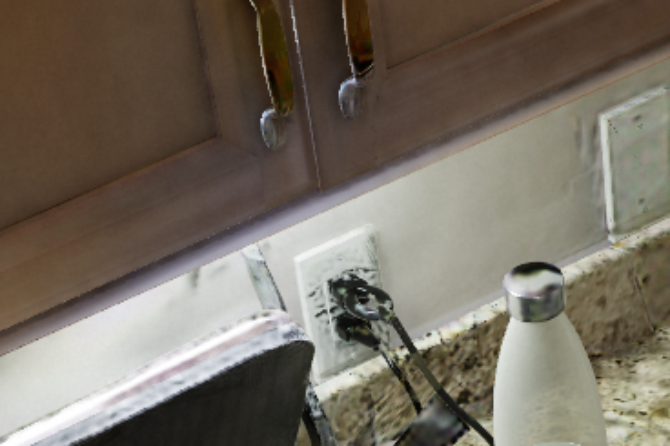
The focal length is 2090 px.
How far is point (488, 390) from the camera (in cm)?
181.0
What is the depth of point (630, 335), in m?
1.859
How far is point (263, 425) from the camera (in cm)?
156.4
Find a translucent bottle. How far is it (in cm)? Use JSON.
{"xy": [561, 390], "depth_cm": 151.8}
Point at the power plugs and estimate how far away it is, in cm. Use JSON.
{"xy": [354, 324], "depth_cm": 170.0}
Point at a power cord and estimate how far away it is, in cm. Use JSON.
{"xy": [417, 357], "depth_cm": 163.9}
